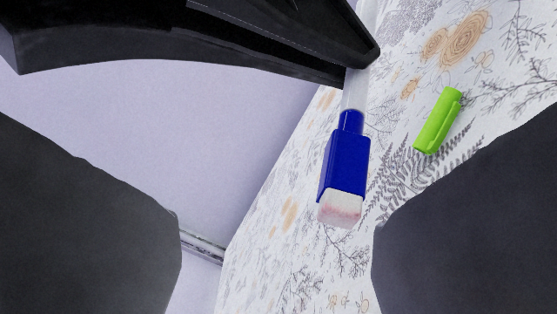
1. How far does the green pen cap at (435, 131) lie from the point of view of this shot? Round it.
approximately 9 inches
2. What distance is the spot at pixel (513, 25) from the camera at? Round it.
approximately 9 inches
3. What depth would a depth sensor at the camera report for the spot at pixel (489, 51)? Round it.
approximately 9 inches
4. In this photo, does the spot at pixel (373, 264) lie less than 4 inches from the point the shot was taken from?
yep
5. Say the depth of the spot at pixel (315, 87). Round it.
approximately 27 inches
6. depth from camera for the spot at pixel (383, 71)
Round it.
approximately 16 inches
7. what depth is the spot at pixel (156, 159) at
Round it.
approximately 29 inches
